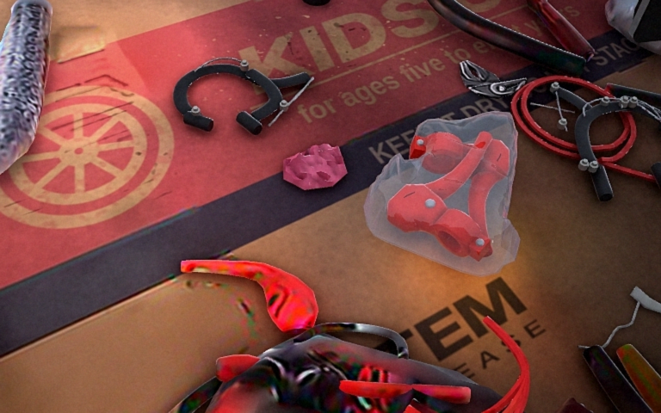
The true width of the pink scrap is 5.6 cm.
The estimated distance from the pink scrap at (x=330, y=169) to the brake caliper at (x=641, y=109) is 31.4 cm.
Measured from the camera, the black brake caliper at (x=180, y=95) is 65.9 cm away.
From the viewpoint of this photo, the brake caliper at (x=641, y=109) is 67.5 cm away.
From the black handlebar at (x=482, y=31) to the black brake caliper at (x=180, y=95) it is 31.4 cm.
